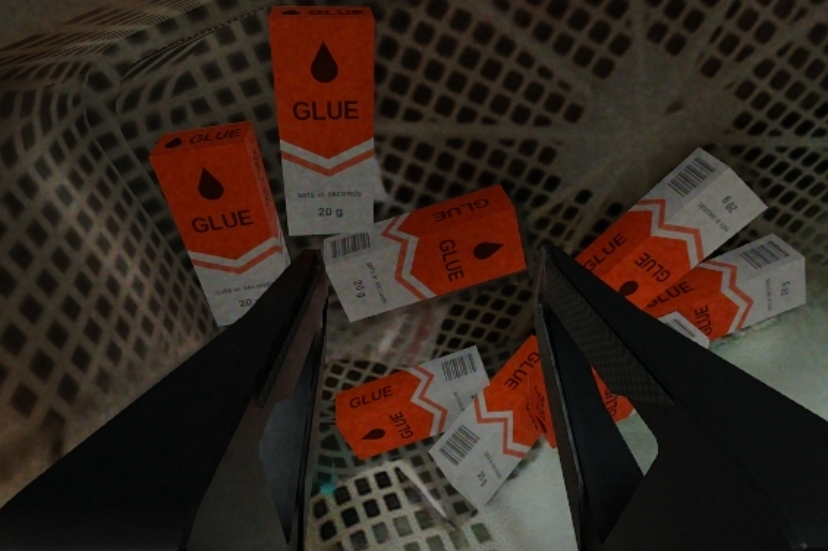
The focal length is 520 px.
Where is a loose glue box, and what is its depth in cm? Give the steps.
Location: (337, 88)
Opposite edges: (320, 5), (320, 234)
Apparent span = 234 − 5 = 229 px
True span ≈ 9.4 cm
Distance from the camera = focal length × true span ÷ apparent span = 520 × 9.4 ÷ 229 = 21.3 cm
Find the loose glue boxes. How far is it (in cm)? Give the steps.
Location: (633, 260)
Opposite edges: (641, 199), (698, 263)
Apparent span = √((698 − 641)² + (263 − 199)²) = 86 px
True span ≈ 4.4 cm
Distance from the camera = focal length × true span ÷ apparent span = 520 × 4.4 ÷ 86 = 26.6 cm
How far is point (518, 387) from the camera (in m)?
0.290
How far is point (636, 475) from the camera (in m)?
0.102
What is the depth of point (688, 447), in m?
0.068
